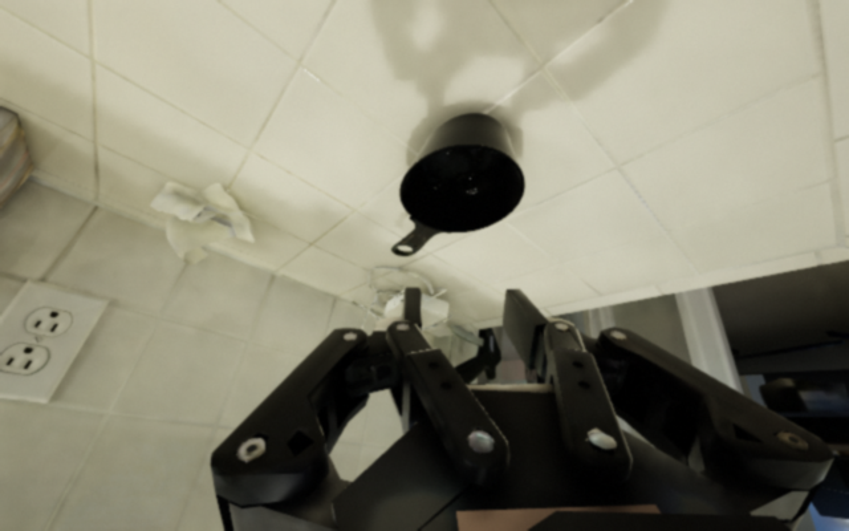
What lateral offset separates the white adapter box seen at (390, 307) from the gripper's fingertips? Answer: 2.2 inches to the left
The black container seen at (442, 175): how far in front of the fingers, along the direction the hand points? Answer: 5.5 inches
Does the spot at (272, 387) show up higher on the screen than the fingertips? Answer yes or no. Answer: No
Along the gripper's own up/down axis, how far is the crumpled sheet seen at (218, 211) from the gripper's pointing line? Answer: 0.2 inches up
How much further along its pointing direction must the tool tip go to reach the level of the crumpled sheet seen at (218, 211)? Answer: 9.5 inches
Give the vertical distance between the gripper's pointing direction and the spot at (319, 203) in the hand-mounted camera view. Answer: 0.7 inches up
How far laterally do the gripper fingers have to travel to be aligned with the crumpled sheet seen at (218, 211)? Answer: 9.6 inches to the left
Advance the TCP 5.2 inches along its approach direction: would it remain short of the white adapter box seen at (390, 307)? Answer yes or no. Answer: Yes
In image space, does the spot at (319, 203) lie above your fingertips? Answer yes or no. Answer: Yes
